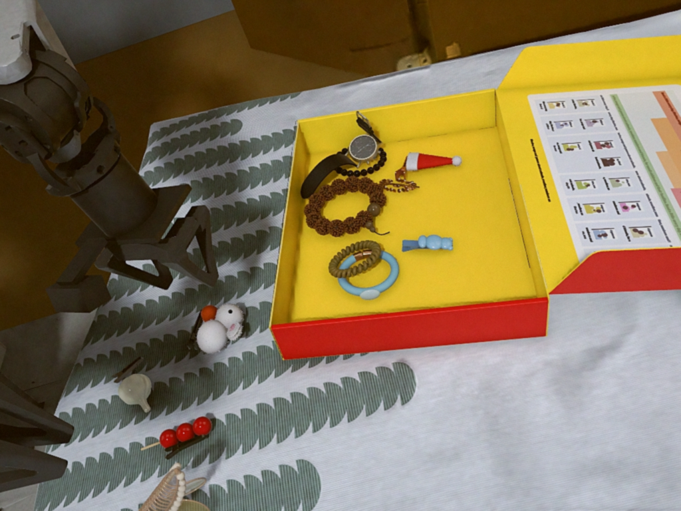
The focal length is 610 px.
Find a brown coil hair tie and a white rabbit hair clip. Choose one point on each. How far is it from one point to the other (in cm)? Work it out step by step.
Brown coil hair tie: pixel (370, 245), depth ~ 67.4 cm
White rabbit hair clip: pixel (225, 324), depth ~ 64.9 cm
Offset across the image ~ 17.8 cm
Depth offset = 67.4 - 64.9 = 2.5 cm
Distance = sqrt(offset across the image**2 + depth offset**2) = sqrt(17.8**2 + 2.5**2) = 18.0 cm
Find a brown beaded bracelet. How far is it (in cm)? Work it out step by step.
Location: (312, 208)
Edges: (304, 208), (384, 204)
Apparent size = sqrt((384 - 304)**2 + (208 - 204)**2) = 80 px
Real size ~ 9.7 cm
Depth = focal length * real size / apparent size = 610 * 9.7 / 80 = 74.0 cm
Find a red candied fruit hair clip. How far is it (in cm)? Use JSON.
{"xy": [171, 439], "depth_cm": 57.4}
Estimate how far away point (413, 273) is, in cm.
65.5
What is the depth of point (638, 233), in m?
0.57
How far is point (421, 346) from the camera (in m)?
0.59
